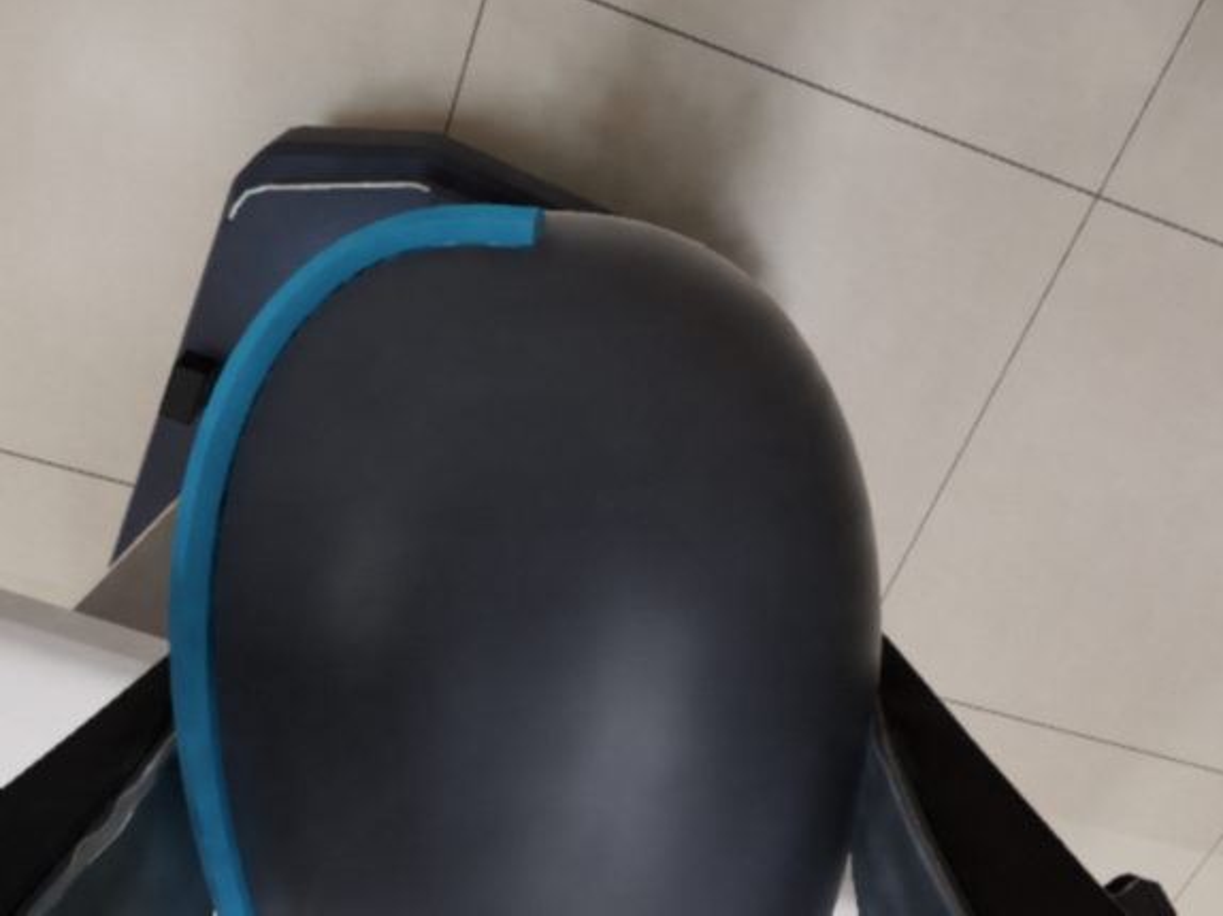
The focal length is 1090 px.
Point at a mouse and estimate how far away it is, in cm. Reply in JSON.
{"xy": [388, 576], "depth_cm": 7.2}
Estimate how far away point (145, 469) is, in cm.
93.2
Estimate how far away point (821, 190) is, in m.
1.037
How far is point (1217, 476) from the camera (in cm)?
120.8
